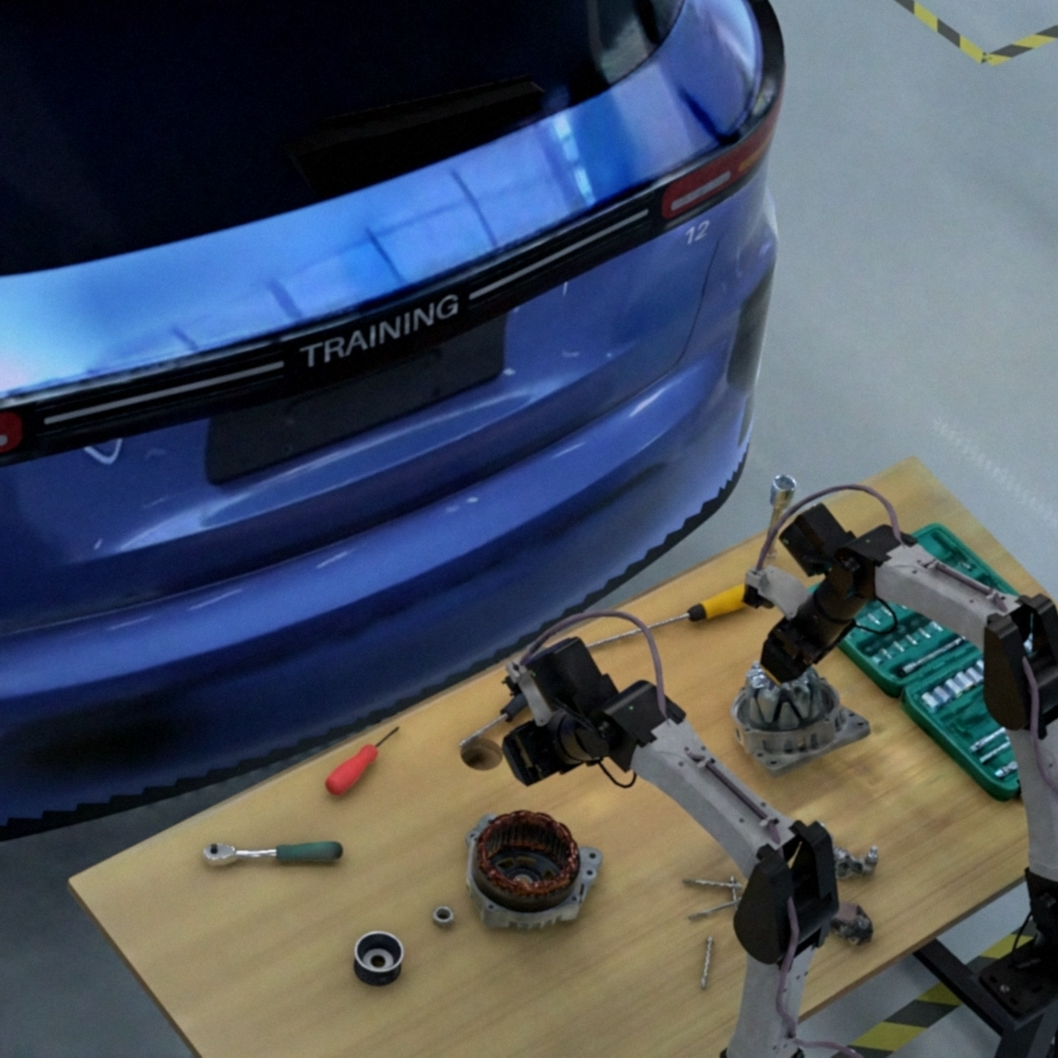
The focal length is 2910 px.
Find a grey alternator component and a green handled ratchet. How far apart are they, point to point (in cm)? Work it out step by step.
Grey alternator component: pixel (784, 719), depth ≈ 352.4 cm
Green handled ratchet: pixel (303, 851), depth ≈ 336.7 cm
Offset in the image plane ≈ 58.5 cm
Depth offset = 352.4 − 336.7 = 15.7 cm
Total distance = √(offset in the image plane² + depth offset²) = √(58.5² + 15.7²) = 60.6 cm
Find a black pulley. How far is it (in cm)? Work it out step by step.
Position in the image: (390, 953)
Edge pixels: (376, 985), (380, 931)
Apparent size = √((380 − 376)² + (985 − 931)²) = 54 px
Actual size ≈ 6.1 cm
Depth = focal length × actual size ÷ apparent size = 2910 × 6.1 ÷ 54 = 328.7 cm
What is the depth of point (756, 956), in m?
2.91
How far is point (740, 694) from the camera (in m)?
3.60
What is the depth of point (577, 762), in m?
3.07
